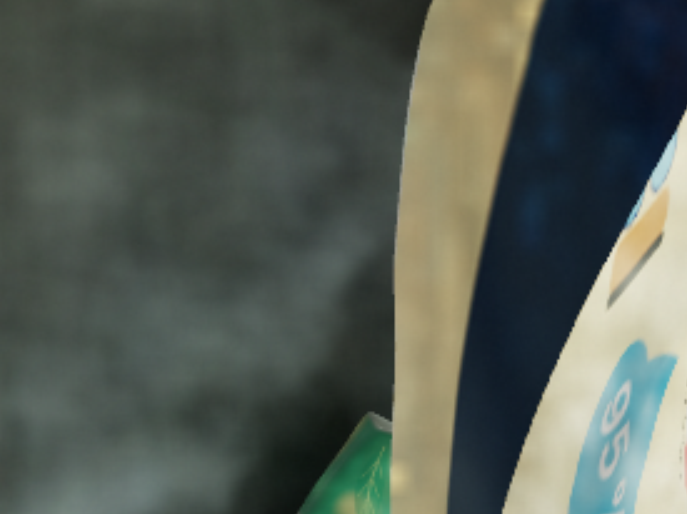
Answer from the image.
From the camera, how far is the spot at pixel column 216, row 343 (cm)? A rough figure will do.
Roughly 21 cm from the viewpoint.
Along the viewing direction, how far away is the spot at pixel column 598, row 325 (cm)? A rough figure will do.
I'd estimate 9 cm.
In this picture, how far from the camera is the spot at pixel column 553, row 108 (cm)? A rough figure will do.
Around 7 cm.
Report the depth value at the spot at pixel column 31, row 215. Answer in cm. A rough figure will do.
Roughly 18 cm.
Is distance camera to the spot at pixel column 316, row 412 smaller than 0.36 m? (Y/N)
Y.
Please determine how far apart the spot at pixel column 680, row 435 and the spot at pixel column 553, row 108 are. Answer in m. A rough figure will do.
Best guess: 0.08 m.
